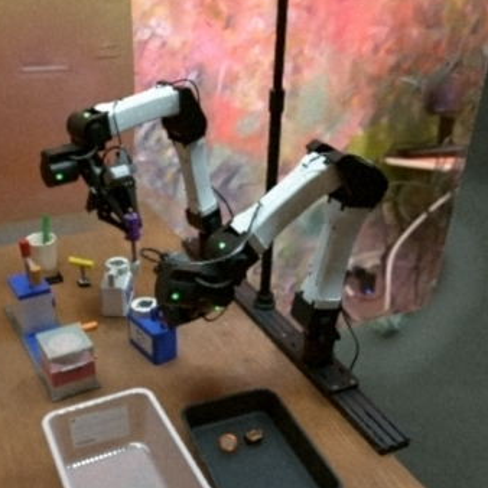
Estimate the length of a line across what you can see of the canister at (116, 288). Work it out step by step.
True size ≈ 14.5 cm
Edge pixels: (116, 257), (116, 317)
Size in the image = 317 - 257 = 60 px
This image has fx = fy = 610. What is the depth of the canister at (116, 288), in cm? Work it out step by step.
Depth = focal length × true size / size in the image = 610 × 14.5 / 60 = 147.4 cm
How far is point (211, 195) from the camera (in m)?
1.49
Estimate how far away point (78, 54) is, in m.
1.70
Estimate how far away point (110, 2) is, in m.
1.67
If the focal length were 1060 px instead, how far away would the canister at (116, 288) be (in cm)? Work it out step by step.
Depth = focal length × true size / size in the image = 1060 × 14.5 / 60 = 256.2 cm
